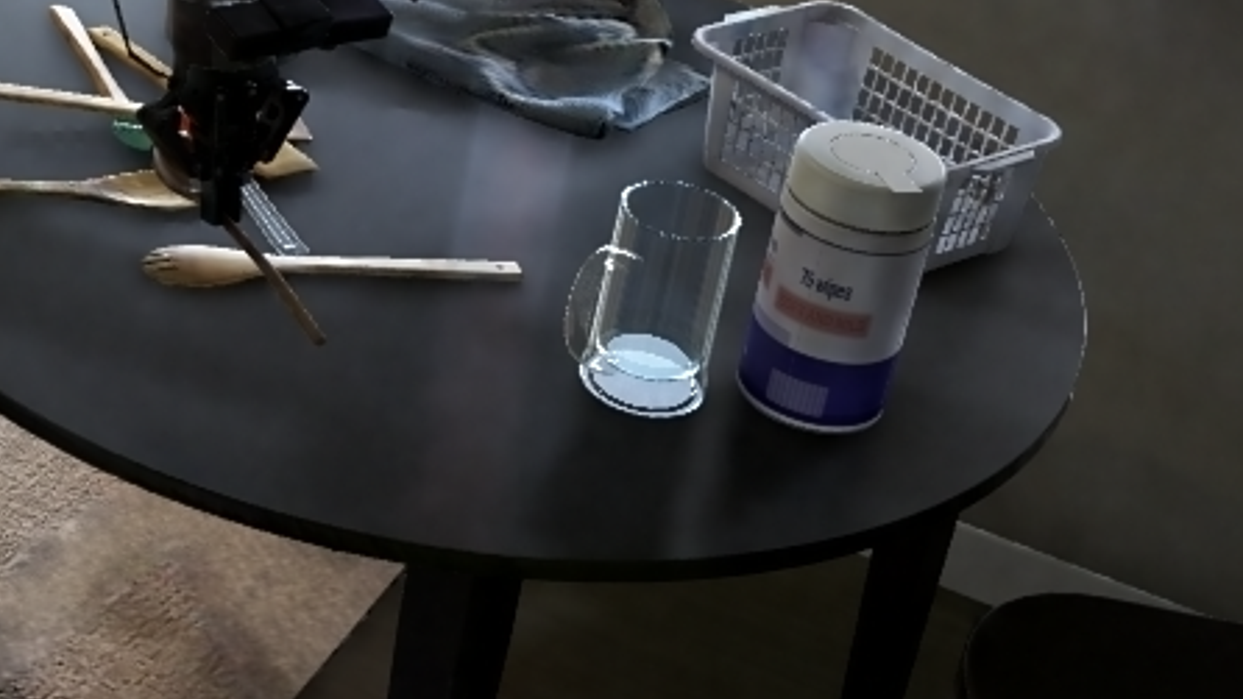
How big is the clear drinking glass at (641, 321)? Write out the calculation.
Actual span ≈ 17.0 cm
Edges: (624, 408), (670, 181)
Apparent span = √((670 − 624)² + (408 − 181)²) = 232 px
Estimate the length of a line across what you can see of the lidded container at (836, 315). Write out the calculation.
Actual span ≈ 11.0 cm
Edges: (755, 294), (905, 334)
Apparent span = √((905 − 755)² + (334 − 294)²) = 155 px
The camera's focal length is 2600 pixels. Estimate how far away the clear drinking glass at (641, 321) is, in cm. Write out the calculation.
Depth = focal length × actual span ÷ apparent span = 2600 × 17.0 ÷ 232 = 190.5 cm
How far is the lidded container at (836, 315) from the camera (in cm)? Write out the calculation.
Depth = focal length × actual span ÷ apparent span = 2600 × 11.0 ÷ 155 = 184.5 cm
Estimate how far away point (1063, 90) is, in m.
2.76
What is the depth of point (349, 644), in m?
2.83
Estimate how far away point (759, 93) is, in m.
2.19
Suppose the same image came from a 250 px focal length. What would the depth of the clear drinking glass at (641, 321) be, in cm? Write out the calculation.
Depth = focal length × actual span ÷ apparent span = 250 × 17.0 ÷ 232 = 18.3 cm
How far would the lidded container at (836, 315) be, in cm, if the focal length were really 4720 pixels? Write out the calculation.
Depth = focal length × actual span ÷ apparent span = 4720 × 11.0 ÷ 155 = 335.0 cm
